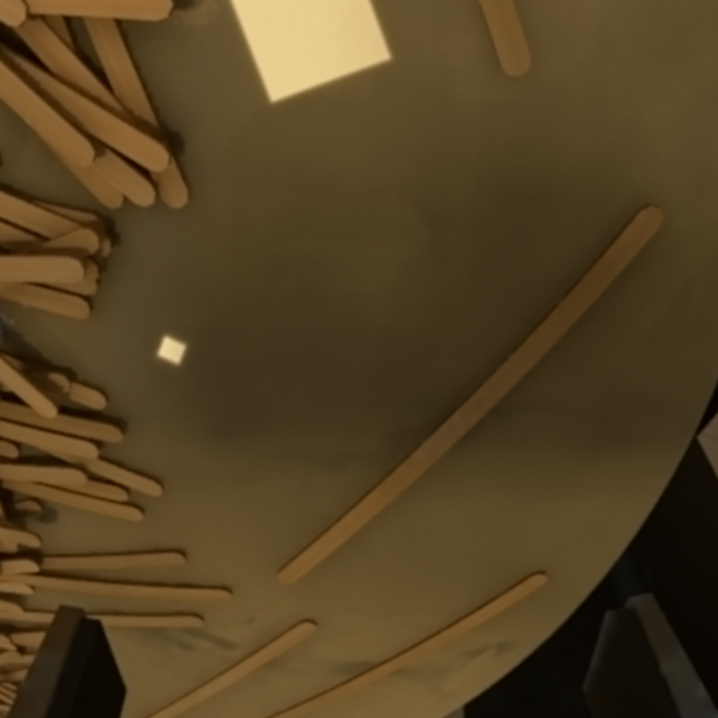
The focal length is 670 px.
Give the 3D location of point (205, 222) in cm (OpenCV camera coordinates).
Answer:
(-3.0, -2.6, 12.6)

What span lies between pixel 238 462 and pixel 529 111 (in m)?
0.10

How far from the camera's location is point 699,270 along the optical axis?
0.13 metres

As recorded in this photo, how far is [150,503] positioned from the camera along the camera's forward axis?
0.17 m

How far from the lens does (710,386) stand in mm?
144

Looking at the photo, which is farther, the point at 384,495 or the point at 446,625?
the point at 446,625

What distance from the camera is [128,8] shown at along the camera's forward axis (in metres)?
0.10

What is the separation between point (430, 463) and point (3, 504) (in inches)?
4.90

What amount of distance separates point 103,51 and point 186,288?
51 mm

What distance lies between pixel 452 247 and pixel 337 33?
4.6cm

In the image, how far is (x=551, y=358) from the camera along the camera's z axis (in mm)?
140

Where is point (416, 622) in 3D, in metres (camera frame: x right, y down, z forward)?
(0.018, 0.082, 0.196)

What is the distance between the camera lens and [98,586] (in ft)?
0.64

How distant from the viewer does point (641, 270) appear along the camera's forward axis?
0.419 ft

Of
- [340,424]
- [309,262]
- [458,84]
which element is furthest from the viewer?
[340,424]

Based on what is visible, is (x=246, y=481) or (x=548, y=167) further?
(x=246, y=481)

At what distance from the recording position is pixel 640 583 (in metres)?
0.28
